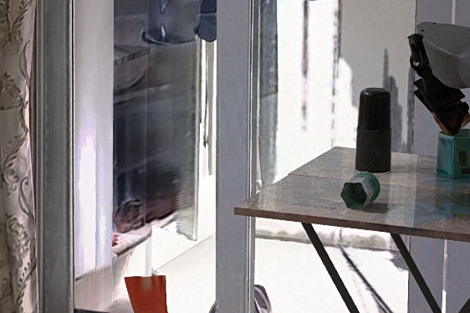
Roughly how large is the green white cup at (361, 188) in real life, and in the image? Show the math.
True size: about 8.7 cm
Endpoints: (345, 203), (376, 176)
Apparent size = sqrt((376 - 345)^2 + (203 - 176)^2) = 41 px
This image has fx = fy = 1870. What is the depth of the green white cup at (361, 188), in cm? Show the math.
Depth = focal length * true size / apparent size = 1870 * 8.7 / 41 = 396.8 cm
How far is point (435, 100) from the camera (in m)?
3.80
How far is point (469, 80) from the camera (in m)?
3.56
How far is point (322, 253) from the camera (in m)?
3.83
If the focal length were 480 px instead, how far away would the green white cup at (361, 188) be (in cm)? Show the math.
Depth = focal length * true size / apparent size = 480 * 8.7 / 41 = 101.9 cm
